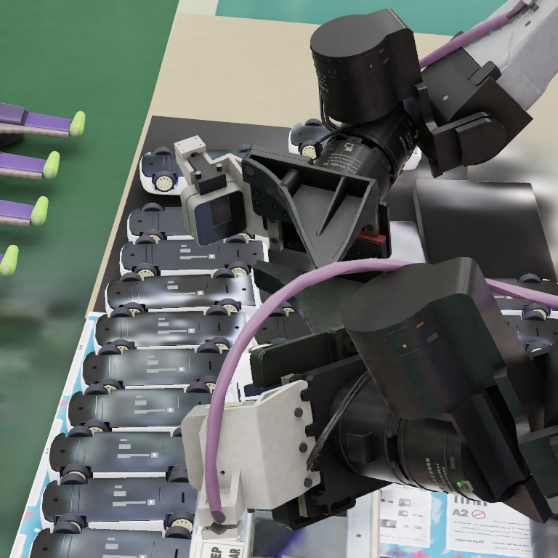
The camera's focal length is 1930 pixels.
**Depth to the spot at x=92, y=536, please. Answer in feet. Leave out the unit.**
4.4

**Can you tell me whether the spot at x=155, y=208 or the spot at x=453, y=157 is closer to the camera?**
spot at x=453, y=157

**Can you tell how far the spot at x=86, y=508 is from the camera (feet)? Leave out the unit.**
4.5

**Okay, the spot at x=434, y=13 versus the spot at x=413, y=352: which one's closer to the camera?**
spot at x=413, y=352

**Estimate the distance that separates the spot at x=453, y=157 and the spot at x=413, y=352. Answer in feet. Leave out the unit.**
1.6

